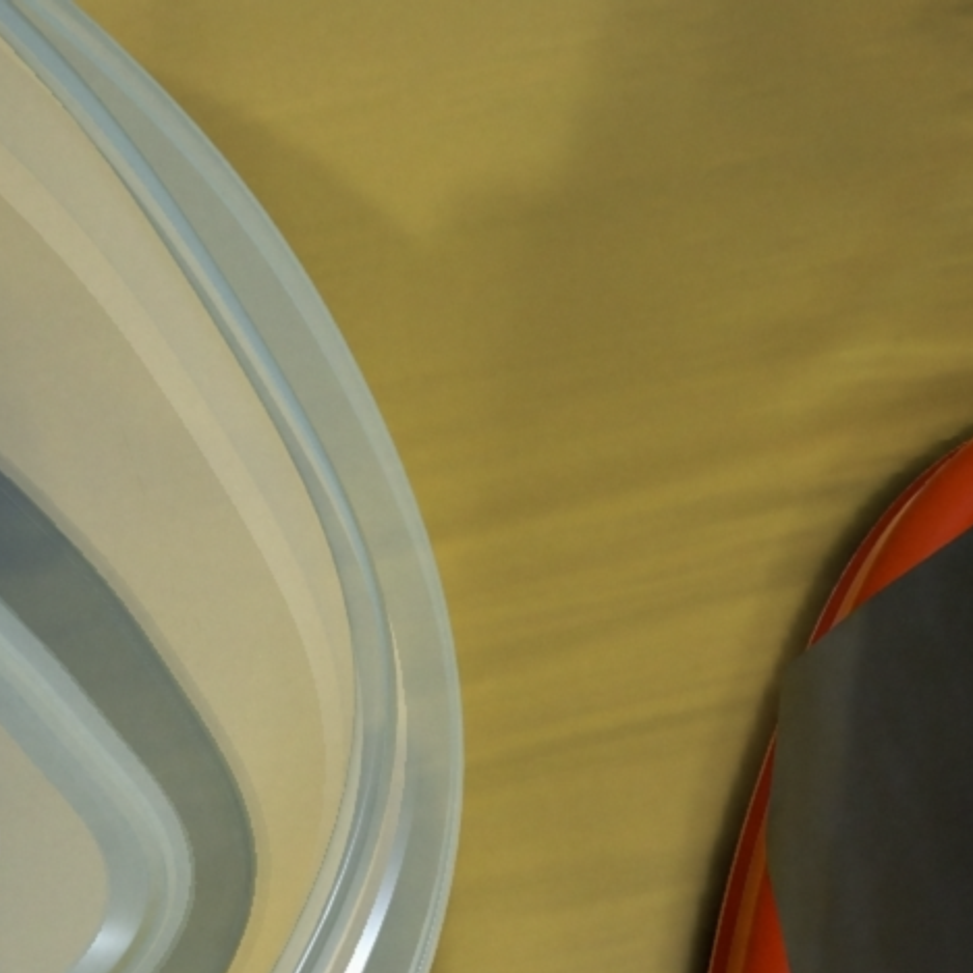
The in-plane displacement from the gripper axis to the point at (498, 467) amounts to 7 mm right and 26 mm down.
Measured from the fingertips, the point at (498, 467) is 85 mm away.
